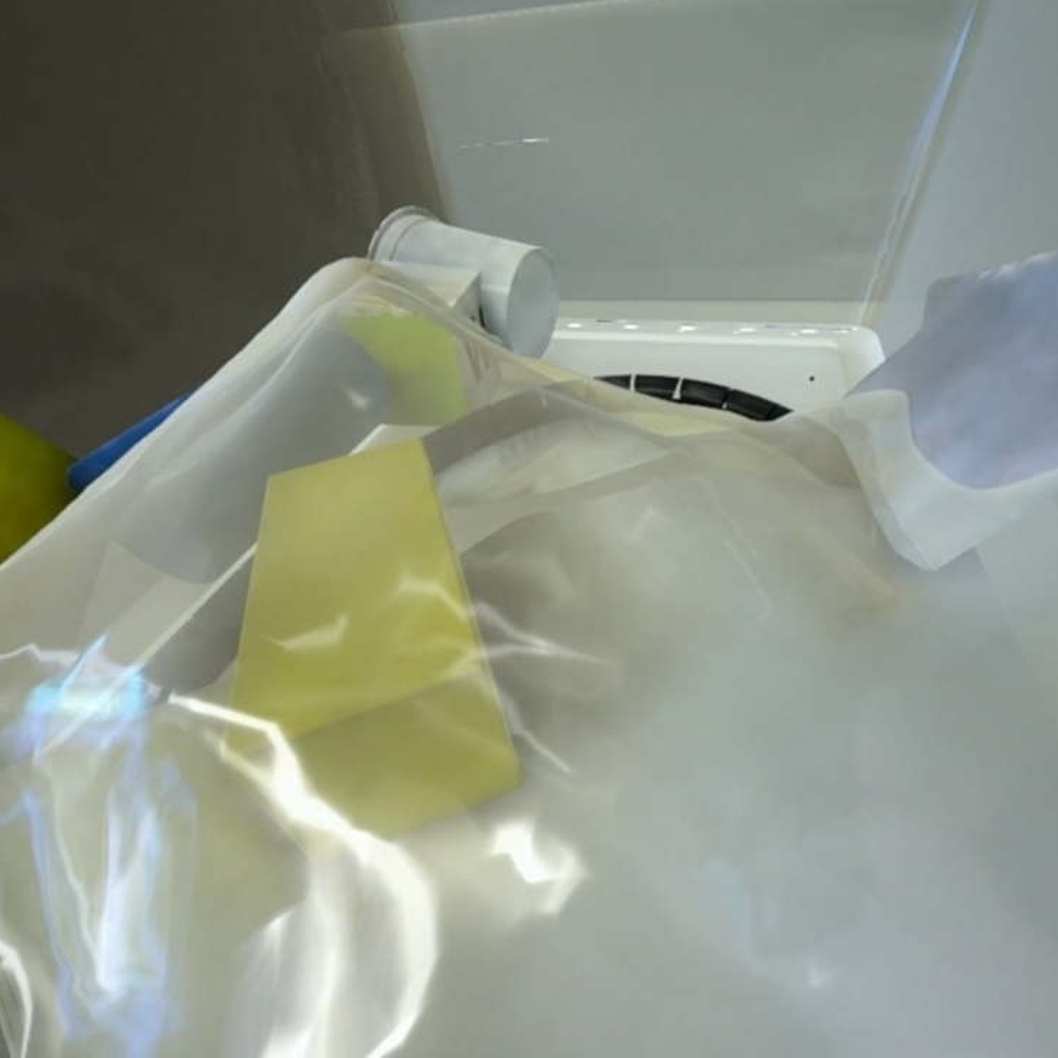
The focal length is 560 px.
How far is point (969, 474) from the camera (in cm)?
7.7
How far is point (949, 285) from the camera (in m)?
0.100
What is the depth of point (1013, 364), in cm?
7.8
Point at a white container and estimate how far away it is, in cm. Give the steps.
Location: (527, 292)
Edges: (379, 226), (556, 314)
Apparent span = sqrt((556 - 379)^2 + (314 - 226)^2) = 198 px
Physical span: about 6.0 cm
Depth = focal length * physical span / apparent span = 560 * 6.0 / 198 = 17.0 cm
